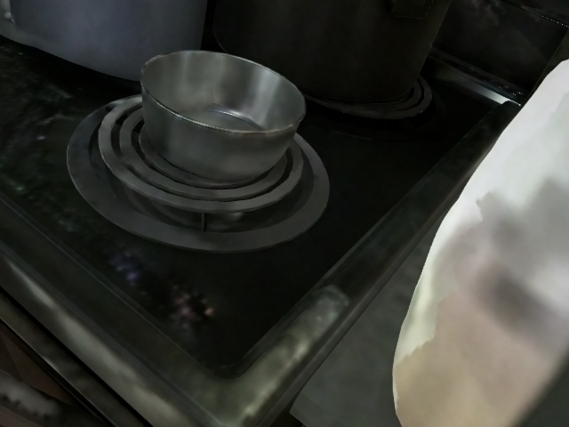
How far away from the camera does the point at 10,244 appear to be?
25.2 centimetres

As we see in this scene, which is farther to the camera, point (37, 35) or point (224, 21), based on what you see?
point (224, 21)

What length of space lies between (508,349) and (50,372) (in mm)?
229

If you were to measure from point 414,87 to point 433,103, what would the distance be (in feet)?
0.111

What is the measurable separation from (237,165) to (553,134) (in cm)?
18.0

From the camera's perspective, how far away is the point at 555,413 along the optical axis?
0.198 metres

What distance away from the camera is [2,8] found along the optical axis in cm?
43.4

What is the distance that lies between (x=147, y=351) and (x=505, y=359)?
15.2 centimetres

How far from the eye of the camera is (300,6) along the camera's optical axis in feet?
1.353

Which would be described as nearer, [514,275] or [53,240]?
[514,275]

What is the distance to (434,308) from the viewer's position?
229 mm

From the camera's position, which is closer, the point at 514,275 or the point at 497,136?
the point at 514,275

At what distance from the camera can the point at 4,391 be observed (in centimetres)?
25.6

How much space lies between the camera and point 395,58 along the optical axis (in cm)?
45.0

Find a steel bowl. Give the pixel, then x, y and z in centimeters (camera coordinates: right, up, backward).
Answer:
(180, 92), at (-7.8, 9.1, -37.9)

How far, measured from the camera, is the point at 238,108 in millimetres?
397

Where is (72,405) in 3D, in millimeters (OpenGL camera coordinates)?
(-114, -103, -271)

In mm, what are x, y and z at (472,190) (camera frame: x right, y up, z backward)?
(85, 10, -229)
